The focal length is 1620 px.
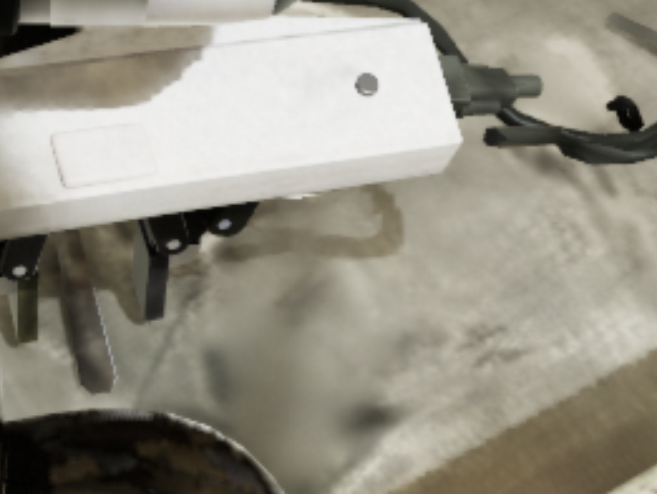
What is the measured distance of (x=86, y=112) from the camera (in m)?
0.403

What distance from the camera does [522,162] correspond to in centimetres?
68.4

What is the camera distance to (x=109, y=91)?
40.7cm

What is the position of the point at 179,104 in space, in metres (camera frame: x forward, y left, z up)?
(0.410, 0.038, 0.036)

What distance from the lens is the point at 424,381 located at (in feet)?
1.983

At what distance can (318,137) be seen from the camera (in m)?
0.416

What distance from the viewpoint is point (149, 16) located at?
12.70 inches

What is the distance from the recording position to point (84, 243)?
0.624 meters

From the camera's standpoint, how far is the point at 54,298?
0.606 metres

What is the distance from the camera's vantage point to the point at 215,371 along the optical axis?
23.44 inches

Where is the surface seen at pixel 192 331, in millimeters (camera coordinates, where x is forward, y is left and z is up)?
(606, 50, -31)
